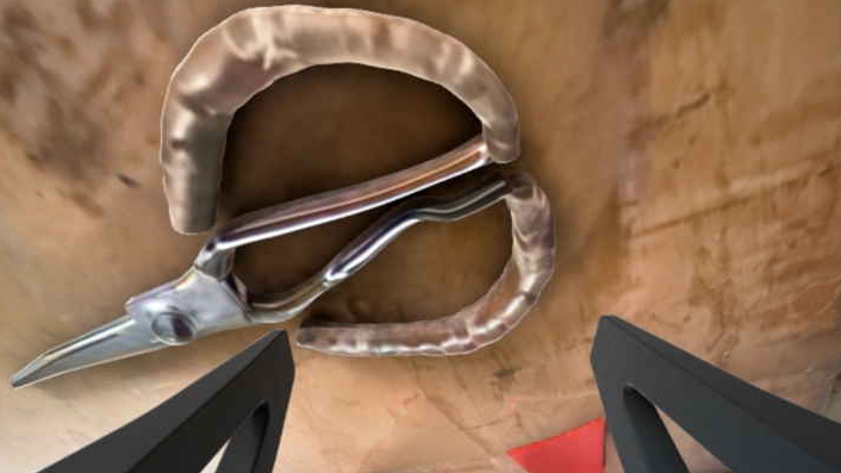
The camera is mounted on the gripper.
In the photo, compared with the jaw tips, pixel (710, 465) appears lower.
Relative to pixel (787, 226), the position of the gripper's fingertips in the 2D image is lower.
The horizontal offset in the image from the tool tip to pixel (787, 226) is 5 inches to the right.
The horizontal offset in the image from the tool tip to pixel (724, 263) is 4 inches to the right.
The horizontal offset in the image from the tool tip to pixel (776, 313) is 6 inches to the right.
